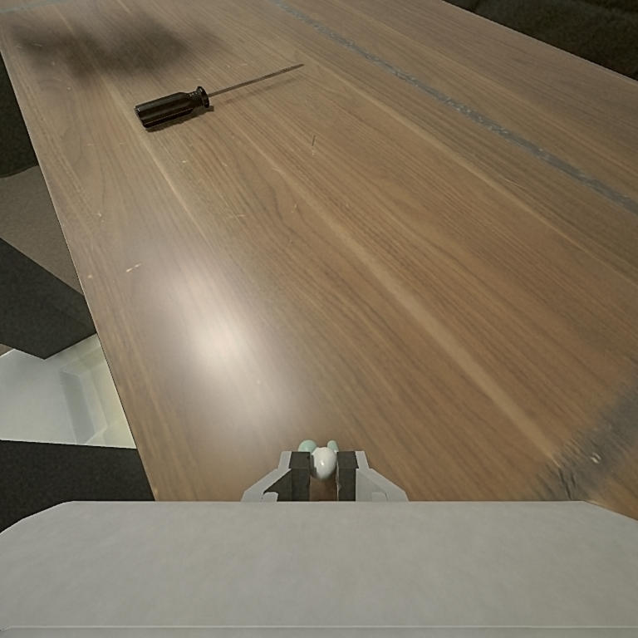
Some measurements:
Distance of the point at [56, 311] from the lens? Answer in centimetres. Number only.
65.6

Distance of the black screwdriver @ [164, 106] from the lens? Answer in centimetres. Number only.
33.3

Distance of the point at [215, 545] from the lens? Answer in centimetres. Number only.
7.8

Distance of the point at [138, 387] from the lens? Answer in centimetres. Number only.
19.7

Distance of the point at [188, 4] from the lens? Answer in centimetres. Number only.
52.7

